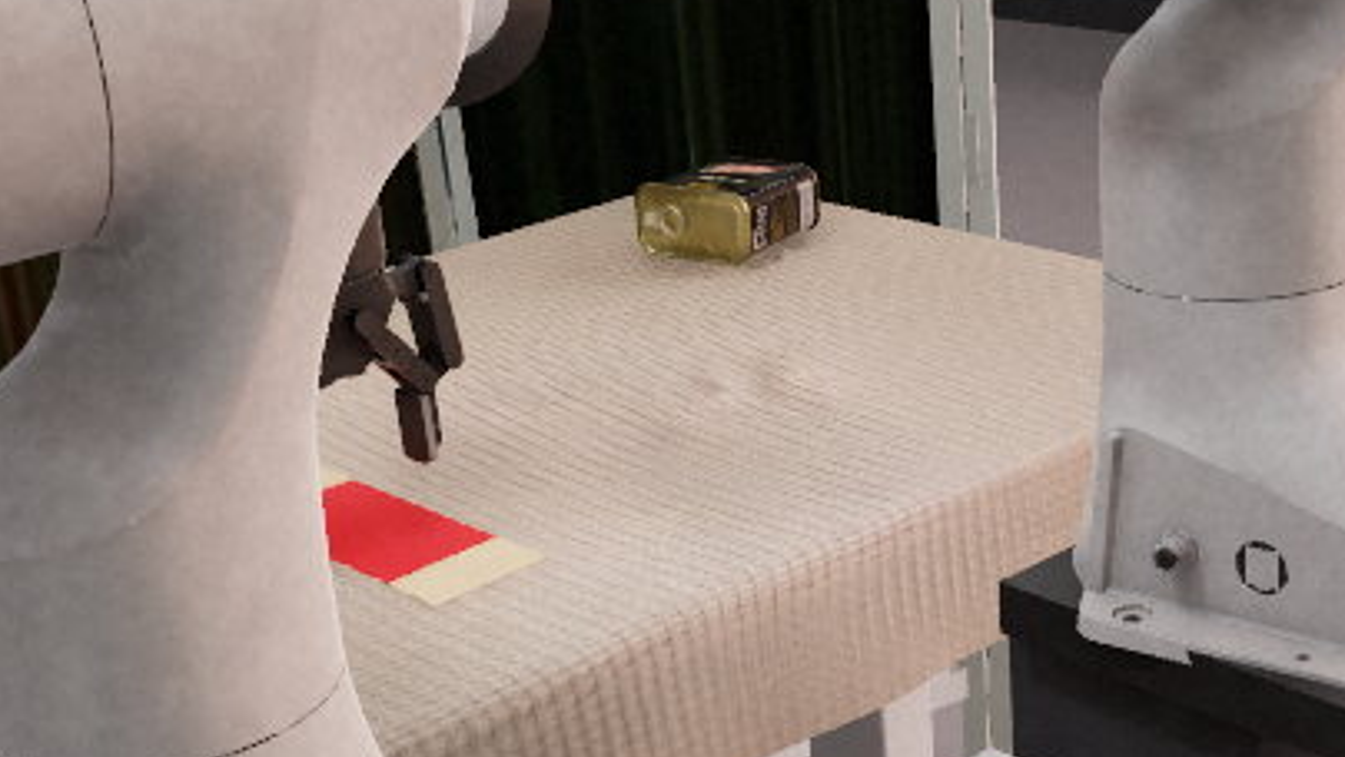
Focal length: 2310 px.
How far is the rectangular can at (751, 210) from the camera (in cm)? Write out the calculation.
Physical size ≈ 12.7 cm
Endpoints: (635, 210), (820, 210)
Size in pixels = 820 - 635 = 185 px
Distance = focal length × physical size / size in pixels = 2310 × 12.7 / 185 = 158.6 cm
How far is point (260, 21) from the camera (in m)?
0.587
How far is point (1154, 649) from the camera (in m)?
0.951
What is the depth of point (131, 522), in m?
0.612
